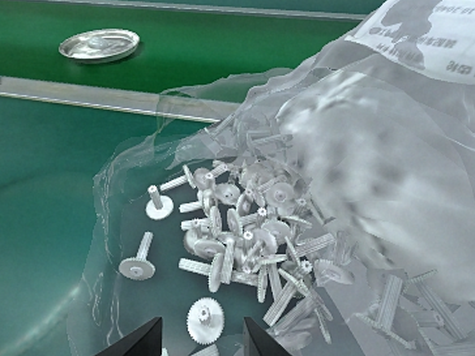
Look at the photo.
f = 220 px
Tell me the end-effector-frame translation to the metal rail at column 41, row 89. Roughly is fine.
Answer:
In the end effector's own frame, reaching the metal rail at column 41, row 89 takes a move of 23 cm to the left, 16 cm up and 20 cm forward.
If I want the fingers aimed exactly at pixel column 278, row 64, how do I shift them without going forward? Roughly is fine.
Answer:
The planar move that aligns the end effector with pixel column 278, row 64 is 10 cm to the right and 22 cm up.
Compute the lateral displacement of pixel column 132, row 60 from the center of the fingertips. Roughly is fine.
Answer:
To be in line with pixel column 132, row 60, the fingertips should slide 14 cm to the left.
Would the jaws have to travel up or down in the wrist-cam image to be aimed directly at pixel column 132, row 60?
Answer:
To point right at pixel column 132, row 60, the image-frame shift for the gripper is up.
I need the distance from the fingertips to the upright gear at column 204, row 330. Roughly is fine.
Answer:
The straight-line distance between the gripper tips and the upright gear at column 204, row 330 is 5 cm.
